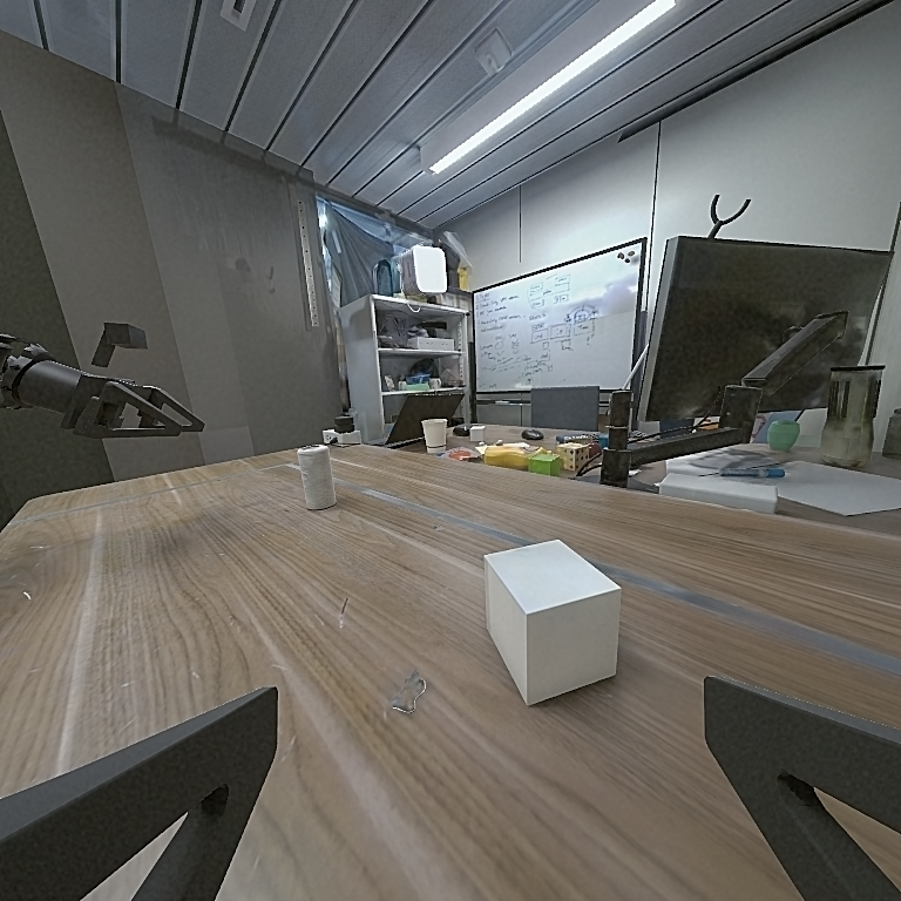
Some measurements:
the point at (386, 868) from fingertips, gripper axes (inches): 1.4 left; 4.7 down; 2.7 forward
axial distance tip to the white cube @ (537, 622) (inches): 4.5
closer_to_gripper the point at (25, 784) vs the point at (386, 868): point at (386, 868)
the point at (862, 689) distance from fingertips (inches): 11.3
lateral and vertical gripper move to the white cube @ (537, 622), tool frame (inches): 1.7 right; 1.6 down
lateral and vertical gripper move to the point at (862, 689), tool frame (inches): 9.5 right; 3.4 down
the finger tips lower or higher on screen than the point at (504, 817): higher
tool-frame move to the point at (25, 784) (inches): 9.3 left; 4.8 down; 4.1 forward
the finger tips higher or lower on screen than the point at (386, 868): higher
